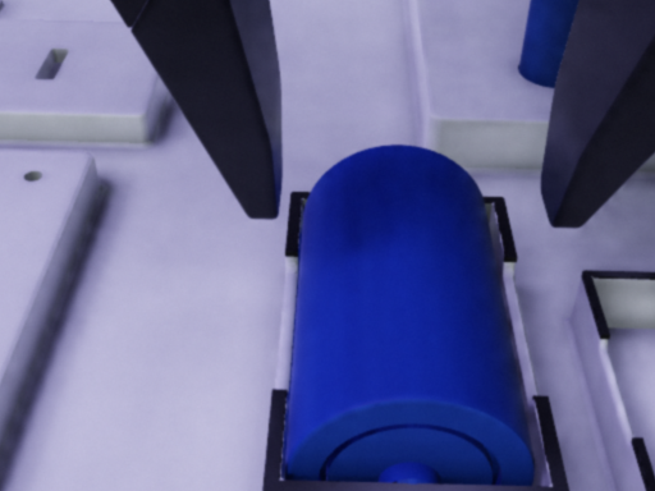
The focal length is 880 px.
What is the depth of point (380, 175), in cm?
14.1
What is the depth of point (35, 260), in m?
0.161
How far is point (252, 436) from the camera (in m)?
0.142
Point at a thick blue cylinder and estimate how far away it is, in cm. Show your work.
Location: (374, 278)
Endpoints: (297, 312), (506, 316)
Size in pixels = √((506 - 297)² + (316 - 312)²) = 209 px
Real size ≈ 3.0 cm
Depth = focal length · real size / size in pixels = 880 · 3.0 / 209 = 12.6 cm
